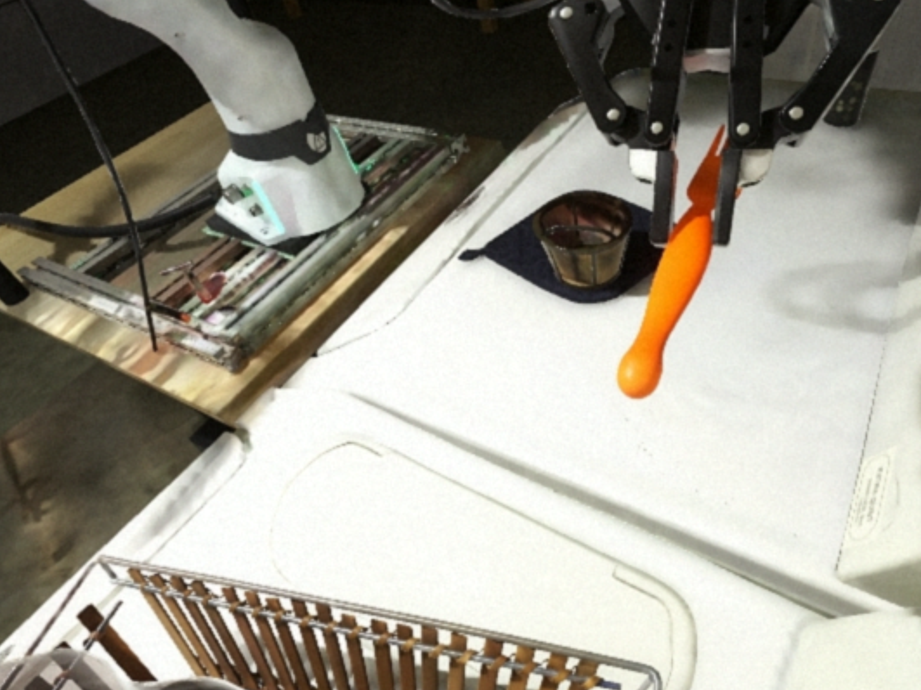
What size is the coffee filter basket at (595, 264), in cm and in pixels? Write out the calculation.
Real size ≈ 9.9 cm
Opposite edges: (582, 192), (582, 291)
Size in pixels = 291 - 192 = 99 px
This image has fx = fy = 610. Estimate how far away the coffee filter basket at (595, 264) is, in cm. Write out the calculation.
Distance from the camera = focal length · real size / size in pixels = 610 · 9.9 / 99 = 61.0 cm
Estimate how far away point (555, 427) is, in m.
0.498
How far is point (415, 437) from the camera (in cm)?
50.5
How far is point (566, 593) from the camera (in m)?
0.395
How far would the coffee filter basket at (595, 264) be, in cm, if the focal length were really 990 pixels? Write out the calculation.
Distance from the camera = focal length · real size / size in pixels = 990 · 9.9 / 99 = 99.0 cm
